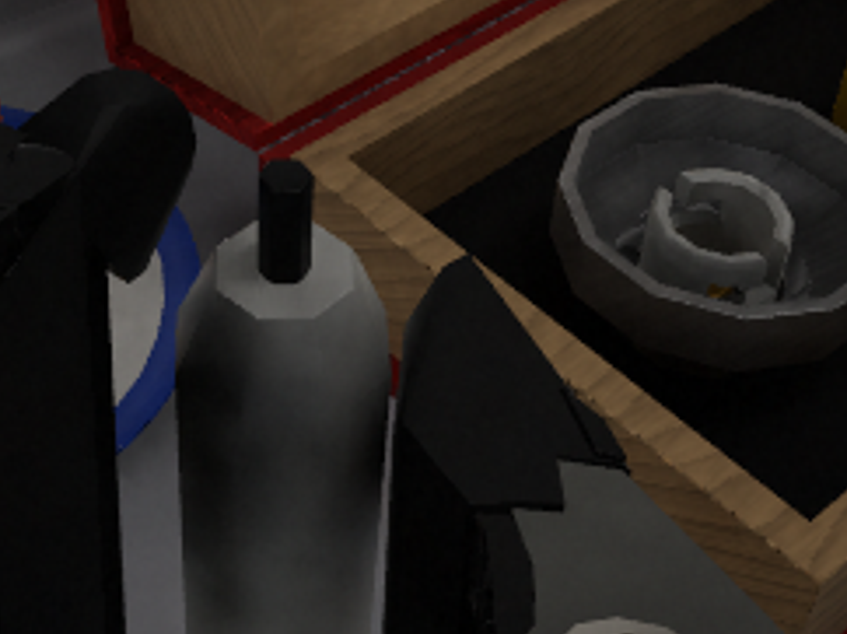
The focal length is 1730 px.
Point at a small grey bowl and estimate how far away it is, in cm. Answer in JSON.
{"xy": [834, 274], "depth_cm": 28.9}
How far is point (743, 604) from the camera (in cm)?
10.3
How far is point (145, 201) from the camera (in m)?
0.11
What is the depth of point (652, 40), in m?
0.34
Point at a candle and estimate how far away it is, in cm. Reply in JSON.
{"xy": [278, 324], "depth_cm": 12.1}
